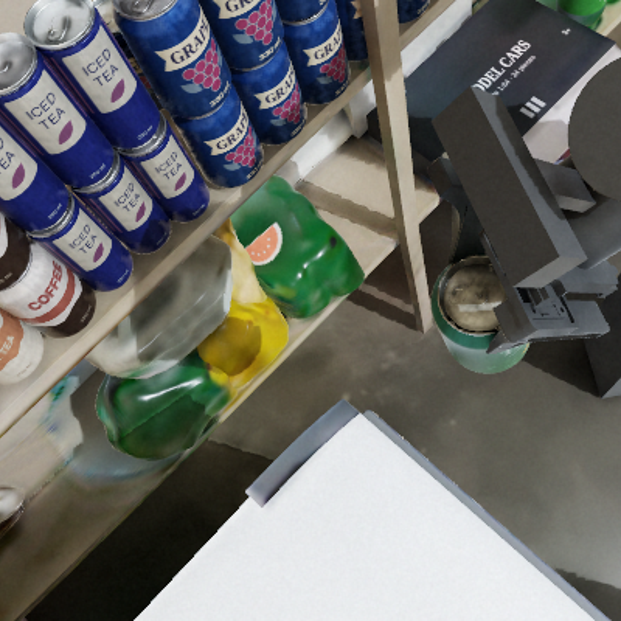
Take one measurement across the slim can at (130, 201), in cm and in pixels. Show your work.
Physical span ≈ 5.0 cm
Edges: (104, 224), (145, 189)
Span in pixels = √((145 - 104)² + (224 - 189)²) = 54 px
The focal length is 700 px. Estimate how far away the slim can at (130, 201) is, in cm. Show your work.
Depth = focal length × physical span / span in pixels = 700 × 5.0 / 54 = 64.8 cm
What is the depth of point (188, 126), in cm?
62.9
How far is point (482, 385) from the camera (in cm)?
150.2
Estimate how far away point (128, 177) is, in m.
0.615
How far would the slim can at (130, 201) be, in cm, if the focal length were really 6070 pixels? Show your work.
Depth = focal length × physical span / span in pixels = 6070 × 5.0 / 54 = 562.0 cm
